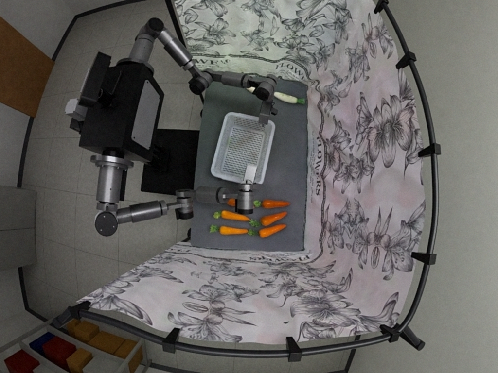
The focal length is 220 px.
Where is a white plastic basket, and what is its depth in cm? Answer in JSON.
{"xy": [220, 174], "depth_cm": 103.3}
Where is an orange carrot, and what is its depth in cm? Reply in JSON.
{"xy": [264, 234], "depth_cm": 108.1}
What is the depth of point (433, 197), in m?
0.333
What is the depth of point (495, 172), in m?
0.649
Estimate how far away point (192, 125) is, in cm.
190.7
